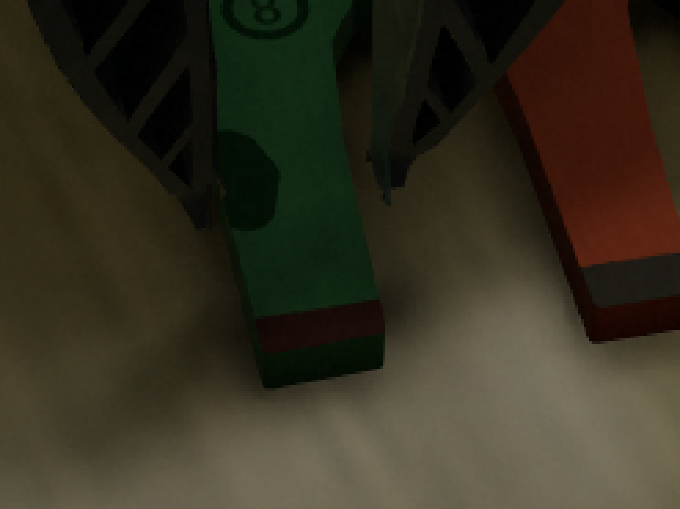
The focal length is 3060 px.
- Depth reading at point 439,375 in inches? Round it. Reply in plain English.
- It's roughly 13 inches from the lens.
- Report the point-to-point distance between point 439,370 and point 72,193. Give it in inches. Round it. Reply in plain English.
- 2 inches or so.
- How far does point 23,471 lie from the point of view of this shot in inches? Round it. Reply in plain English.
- Estimated at 13 inches.
